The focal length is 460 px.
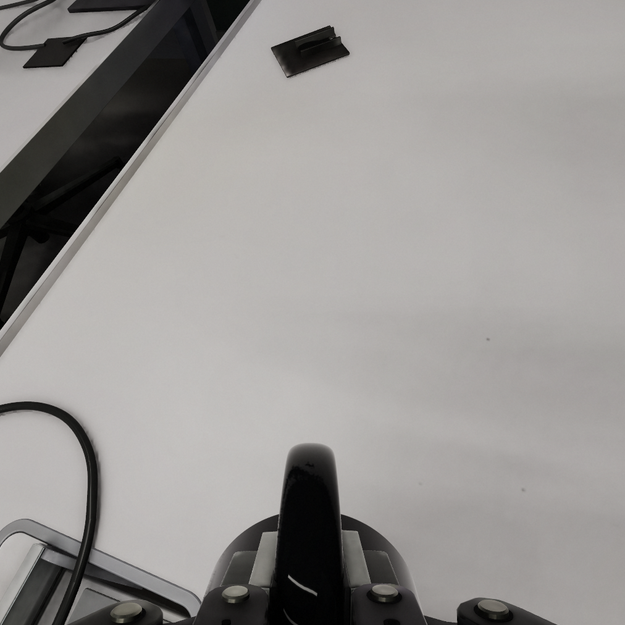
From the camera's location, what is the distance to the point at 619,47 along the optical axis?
1.474ft

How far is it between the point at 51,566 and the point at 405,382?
0.255 meters

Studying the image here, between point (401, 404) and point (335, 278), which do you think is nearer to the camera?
point (401, 404)

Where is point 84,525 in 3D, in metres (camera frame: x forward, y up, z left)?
(0.292, -0.135, 0.144)

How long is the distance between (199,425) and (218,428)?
0.048ft

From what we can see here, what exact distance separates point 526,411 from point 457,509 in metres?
0.074

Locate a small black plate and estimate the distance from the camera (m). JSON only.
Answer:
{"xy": [291, 58], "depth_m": 0.543}

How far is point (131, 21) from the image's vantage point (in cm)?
68.5

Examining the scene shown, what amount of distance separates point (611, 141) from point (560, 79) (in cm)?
9.7

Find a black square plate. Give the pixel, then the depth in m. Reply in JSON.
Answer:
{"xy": [52, 57], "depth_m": 0.662}

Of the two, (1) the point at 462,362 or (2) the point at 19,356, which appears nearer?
(1) the point at 462,362

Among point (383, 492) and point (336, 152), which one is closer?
point (383, 492)

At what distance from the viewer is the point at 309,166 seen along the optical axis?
1.440 feet

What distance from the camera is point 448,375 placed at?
30.2 cm

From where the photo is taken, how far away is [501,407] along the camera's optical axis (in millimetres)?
285

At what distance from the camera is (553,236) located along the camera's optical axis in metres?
0.345

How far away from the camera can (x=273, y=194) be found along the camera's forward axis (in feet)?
1.400

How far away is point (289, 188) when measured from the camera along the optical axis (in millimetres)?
428

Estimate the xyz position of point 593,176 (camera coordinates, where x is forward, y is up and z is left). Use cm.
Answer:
(36.9, 10.8, -22.4)
